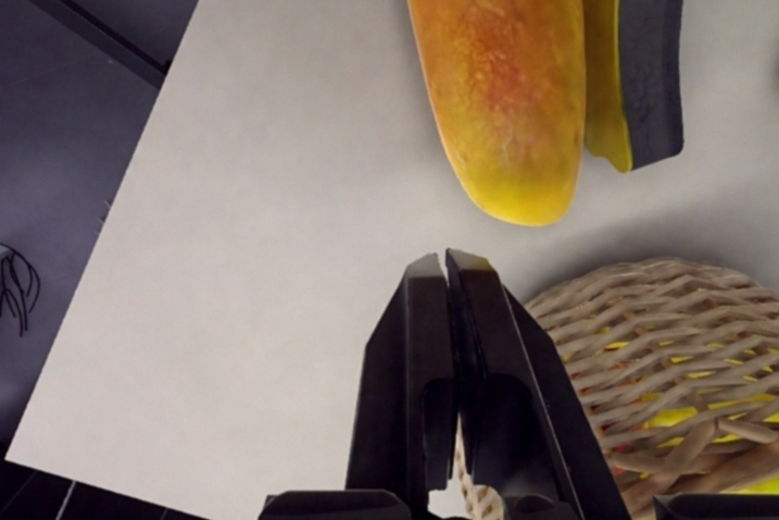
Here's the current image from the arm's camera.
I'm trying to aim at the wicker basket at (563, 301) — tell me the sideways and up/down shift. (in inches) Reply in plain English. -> Aligning the claw with the wicker basket at (563, 301) in the end effector's frame takes 2.7 inches to the right and 2.3 inches down.
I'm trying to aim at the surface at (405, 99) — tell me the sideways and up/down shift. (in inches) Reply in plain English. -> Aligning the claw with the surface at (405, 99) in the end effector's frame takes 0.4 inches to the left and 1.3 inches up.
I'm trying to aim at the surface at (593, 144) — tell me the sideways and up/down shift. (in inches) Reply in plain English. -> Aligning the claw with the surface at (593, 144) in the end effector's frame takes 2.8 inches to the right and 0.6 inches up.
